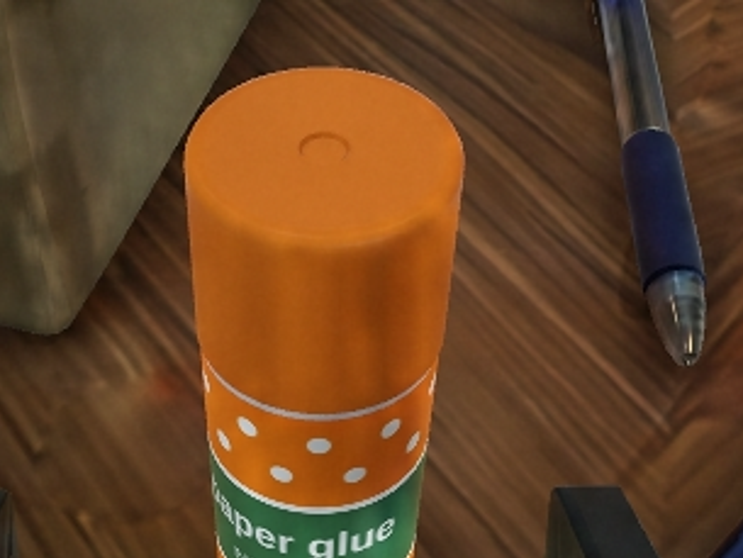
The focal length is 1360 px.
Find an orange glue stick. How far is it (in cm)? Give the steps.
Position in the image: (291, 539)
Edges: (217, 547), (413, 551)
Size in the image = sqrt((413 - 217)^2 + (551 - 547)^2) = 196 px
True size: about 2.5 cm
Distance = focal length * true size / size in the image = 1360 * 2.5 / 196 = 17.3 cm
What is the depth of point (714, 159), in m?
0.283
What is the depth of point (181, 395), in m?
0.246
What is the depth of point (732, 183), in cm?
27.9
